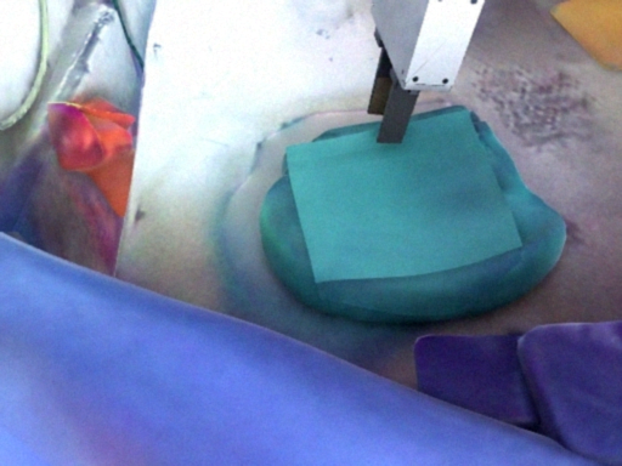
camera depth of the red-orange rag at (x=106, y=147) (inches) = 27.2
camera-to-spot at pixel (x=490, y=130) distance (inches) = 23.0
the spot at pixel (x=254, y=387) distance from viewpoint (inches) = 12.3
